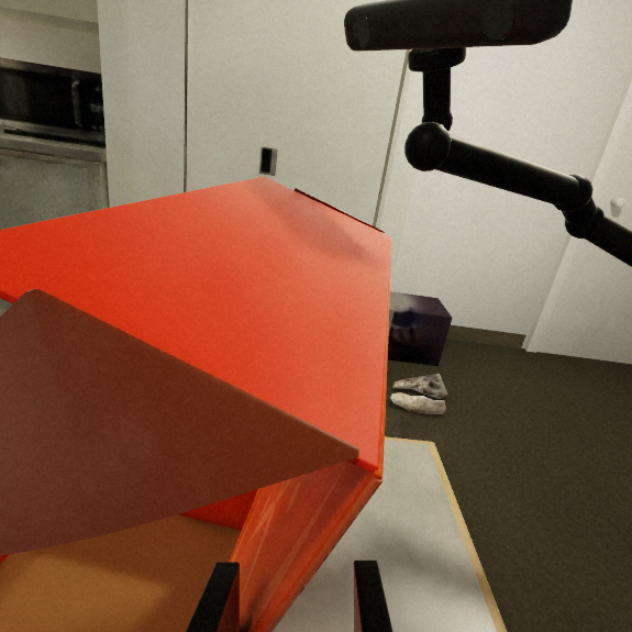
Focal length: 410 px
What's the distance from my viewpoint to point [473, 150]? (Unit: mm) Leave out the unit.
321
From the camera's point of view, is point [172, 522] or point [557, 506] farther away?
point [557, 506]
Give the depth of point [246, 623] relative to the camera. (Unit: mm) Leave out the unit.
112
Estimate depth: point [430, 81]. (Unit: mm) Leave out the unit.
296
Depth check: which is nearer the camera, point [215, 200] or point [192, 622]?
point [192, 622]
